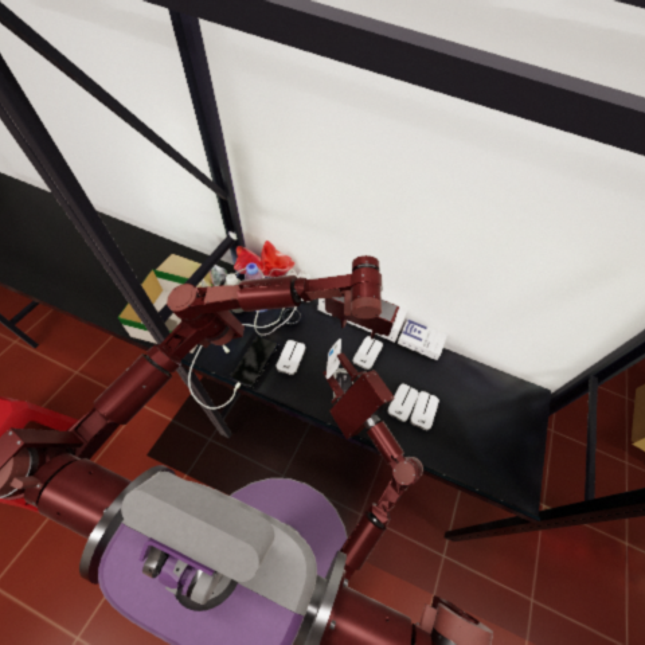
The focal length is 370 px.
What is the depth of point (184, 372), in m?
1.176
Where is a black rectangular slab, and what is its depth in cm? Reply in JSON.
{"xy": [245, 374], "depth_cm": 108.4}
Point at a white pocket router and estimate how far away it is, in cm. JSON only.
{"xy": [367, 351], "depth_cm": 116.3}
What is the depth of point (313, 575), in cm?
50.3
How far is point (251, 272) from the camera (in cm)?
106.6
